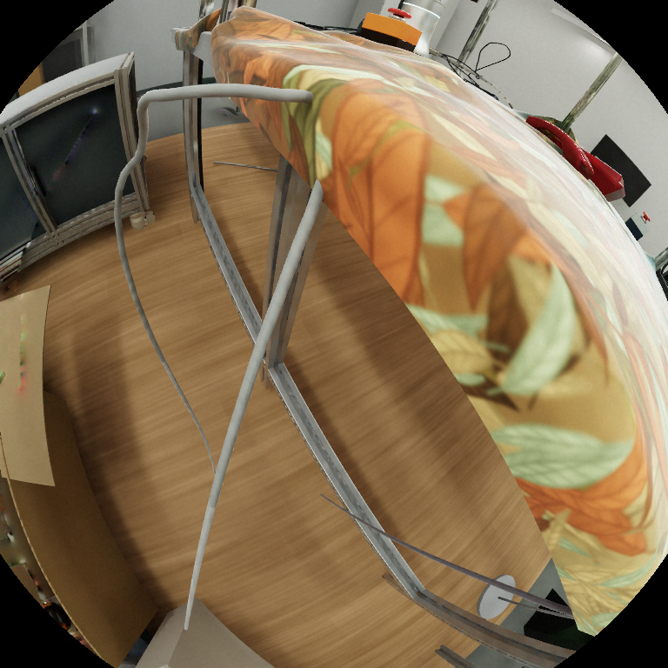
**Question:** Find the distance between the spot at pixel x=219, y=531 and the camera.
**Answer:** around 0.542 metres

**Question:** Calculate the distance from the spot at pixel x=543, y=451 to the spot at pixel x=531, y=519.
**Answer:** around 1.273 metres

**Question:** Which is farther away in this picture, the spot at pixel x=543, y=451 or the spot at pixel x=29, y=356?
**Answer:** the spot at pixel x=29, y=356

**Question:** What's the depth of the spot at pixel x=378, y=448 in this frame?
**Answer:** around 0.756 metres

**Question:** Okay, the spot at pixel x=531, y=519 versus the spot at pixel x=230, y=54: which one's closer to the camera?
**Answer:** the spot at pixel x=230, y=54

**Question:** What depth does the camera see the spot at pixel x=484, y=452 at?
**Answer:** around 0.832 metres

